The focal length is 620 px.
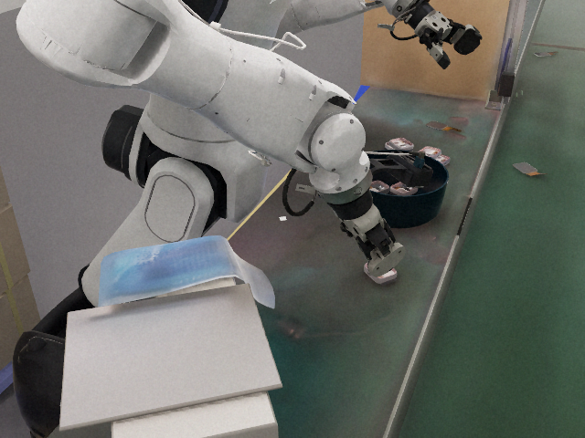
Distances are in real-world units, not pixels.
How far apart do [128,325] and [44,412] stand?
89.4cm

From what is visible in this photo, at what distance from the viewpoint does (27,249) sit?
2.42 meters

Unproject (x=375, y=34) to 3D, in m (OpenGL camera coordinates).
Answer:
(0.210, 0.471, -1.584)

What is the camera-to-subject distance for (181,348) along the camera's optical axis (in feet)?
1.93

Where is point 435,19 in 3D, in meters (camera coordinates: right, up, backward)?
(0.293, 0.410, -1.277)

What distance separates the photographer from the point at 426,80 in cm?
159.2

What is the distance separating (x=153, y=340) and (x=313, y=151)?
0.28 m

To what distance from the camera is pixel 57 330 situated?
1.65 metres

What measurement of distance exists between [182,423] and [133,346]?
0.340ft

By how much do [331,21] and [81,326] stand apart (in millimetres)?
942

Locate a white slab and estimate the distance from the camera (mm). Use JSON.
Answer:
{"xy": [111, 370], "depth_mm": 562}

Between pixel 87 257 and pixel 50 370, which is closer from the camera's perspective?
pixel 50 370

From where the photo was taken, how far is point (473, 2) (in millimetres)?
1456

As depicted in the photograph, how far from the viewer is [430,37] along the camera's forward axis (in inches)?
50.86

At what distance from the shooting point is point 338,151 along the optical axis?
2.396 ft

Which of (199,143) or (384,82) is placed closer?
(199,143)

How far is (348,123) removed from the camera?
28.46 inches

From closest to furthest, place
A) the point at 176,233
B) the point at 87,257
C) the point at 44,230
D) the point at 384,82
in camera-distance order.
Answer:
the point at 176,233, the point at 384,82, the point at 87,257, the point at 44,230
